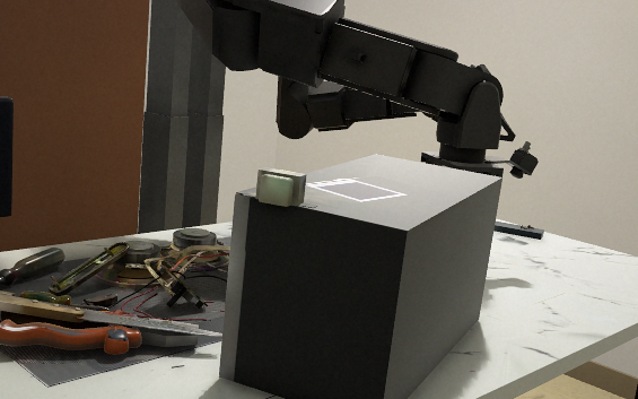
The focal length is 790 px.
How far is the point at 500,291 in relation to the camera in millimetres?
940

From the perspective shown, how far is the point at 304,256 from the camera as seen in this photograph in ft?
1.906

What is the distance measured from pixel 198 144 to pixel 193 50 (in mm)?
182

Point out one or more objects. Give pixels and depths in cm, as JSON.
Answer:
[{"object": "wooden-handled knife", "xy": [7, 304], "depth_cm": 65.9}, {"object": "black cover", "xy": [514, 230], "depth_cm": 123.1}, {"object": "black speaker cabinet", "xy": [316, 330], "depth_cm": 58.6}]

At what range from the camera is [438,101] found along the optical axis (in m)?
0.927

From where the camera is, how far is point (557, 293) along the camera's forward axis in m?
0.954

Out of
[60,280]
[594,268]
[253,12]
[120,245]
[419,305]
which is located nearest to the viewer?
[419,305]

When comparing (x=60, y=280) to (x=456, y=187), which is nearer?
(x=456, y=187)

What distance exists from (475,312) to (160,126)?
2.786 feet

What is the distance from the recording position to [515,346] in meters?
0.768

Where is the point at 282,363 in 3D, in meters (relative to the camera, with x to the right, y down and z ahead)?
(-0.028, 0.125, 0.604)

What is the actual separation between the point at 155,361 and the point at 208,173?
93.6 centimetres

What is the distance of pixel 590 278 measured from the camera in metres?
1.033

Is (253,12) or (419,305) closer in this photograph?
(419,305)

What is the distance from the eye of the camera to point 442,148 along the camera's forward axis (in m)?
0.976

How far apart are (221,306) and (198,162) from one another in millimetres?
805

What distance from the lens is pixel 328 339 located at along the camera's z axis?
0.583 m

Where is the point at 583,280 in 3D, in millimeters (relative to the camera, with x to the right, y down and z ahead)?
(341, 105, 1019)
